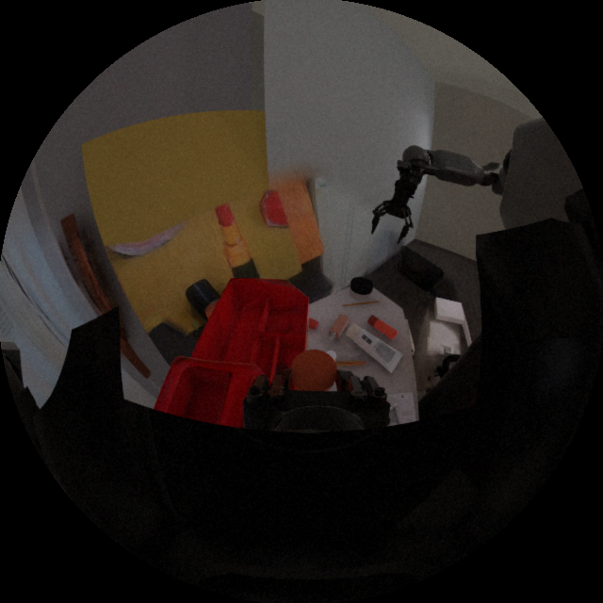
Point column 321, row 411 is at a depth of 8 cm.
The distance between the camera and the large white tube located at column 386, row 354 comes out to 53 cm.
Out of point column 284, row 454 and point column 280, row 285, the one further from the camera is point column 280, row 285.
